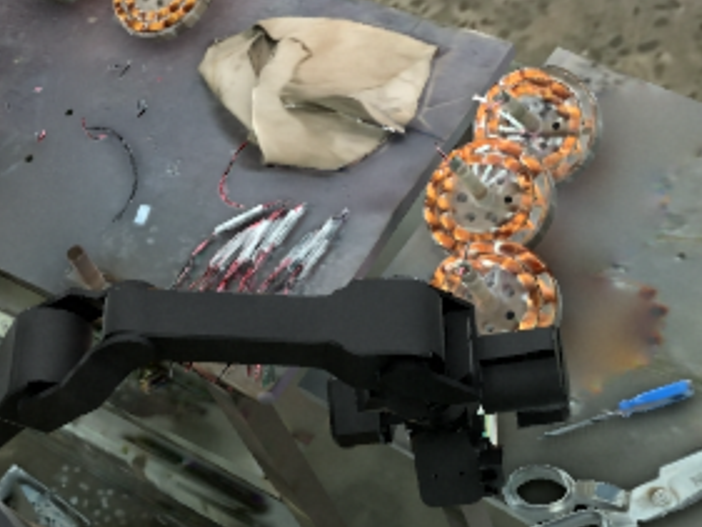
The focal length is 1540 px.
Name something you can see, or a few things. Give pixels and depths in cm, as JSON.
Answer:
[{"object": "beige rag", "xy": [341, 113], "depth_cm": 151.8}, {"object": "steel shears", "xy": [653, 493], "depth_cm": 126.0}]

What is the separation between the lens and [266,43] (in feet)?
5.248

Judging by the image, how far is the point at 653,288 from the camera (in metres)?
1.382

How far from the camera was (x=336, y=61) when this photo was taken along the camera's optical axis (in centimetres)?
155.3

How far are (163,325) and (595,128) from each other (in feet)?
1.849

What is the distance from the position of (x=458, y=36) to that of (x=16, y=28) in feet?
1.707

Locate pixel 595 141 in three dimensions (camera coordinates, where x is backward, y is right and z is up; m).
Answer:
(-1.433, 0.228, 0.114)

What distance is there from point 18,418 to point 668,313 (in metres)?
0.589

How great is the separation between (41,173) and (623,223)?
601 millimetres

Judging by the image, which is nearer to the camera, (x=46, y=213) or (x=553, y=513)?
(x=553, y=513)

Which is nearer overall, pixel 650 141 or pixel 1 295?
pixel 650 141

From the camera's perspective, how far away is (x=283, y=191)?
150.2 cm

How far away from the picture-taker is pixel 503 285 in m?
1.365

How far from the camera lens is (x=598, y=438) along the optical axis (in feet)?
4.309

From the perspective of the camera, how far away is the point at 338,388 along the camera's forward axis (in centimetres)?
121.6

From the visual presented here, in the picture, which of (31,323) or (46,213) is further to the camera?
(46,213)

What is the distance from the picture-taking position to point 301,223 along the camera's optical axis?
147.5 cm

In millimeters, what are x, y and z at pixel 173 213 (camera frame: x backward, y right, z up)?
(-1520, -176, 50)
